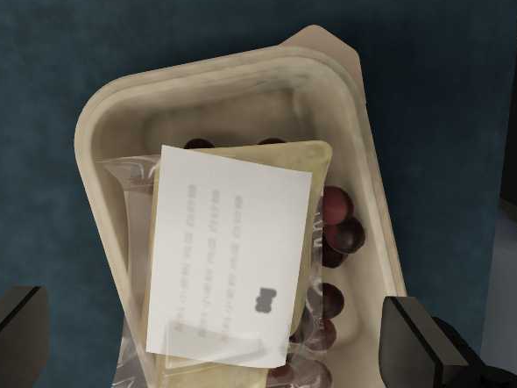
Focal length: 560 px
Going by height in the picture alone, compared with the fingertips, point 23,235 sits higher.
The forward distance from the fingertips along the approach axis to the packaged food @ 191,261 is 6 cm.
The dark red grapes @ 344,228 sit 11 cm from the gripper's fingertips.
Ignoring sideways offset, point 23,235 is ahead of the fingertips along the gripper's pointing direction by 16 cm.
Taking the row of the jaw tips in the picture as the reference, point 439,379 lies below it.
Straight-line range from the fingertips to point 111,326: 19 cm.
